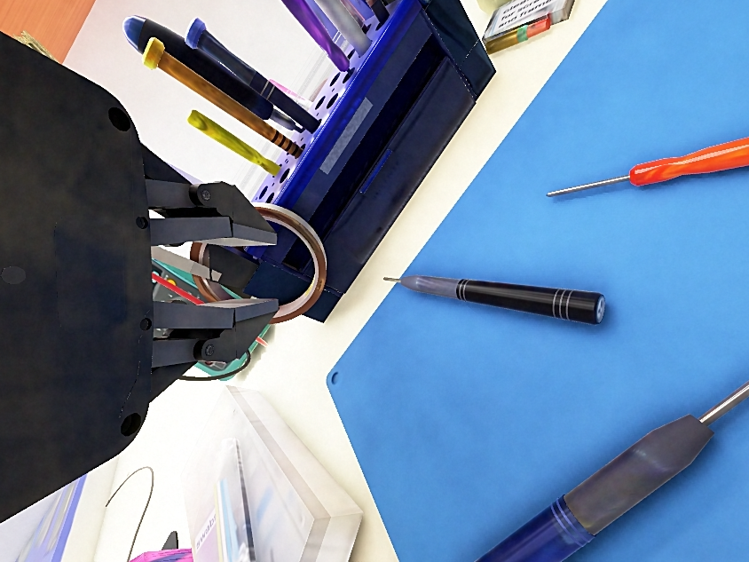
Prompt: What's the fingertip-to-target distance if the target is the small purple screwdriver at x=335, y=52? [cm] Reply in plain English.
Response: I'd put it at 14.5 cm.

Prompt: Looking through the gripper camera, what's the vertical distance between the gripper's aim line and the brown tape roll at x=277, y=216? [cm] Reply in plain English.
Response: 3.6 cm up.

Prompt: Operator here: in the gripper camera, should I jog up or down to aim at the spot at pixel x=409, y=186? Reply in plain English.
Response: It has to go up to point at the spot at pixel x=409, y=186.

Prompt: Align with the spot at pixel x=601, y=28: left or right? Reply in plain English.
Response: Right.

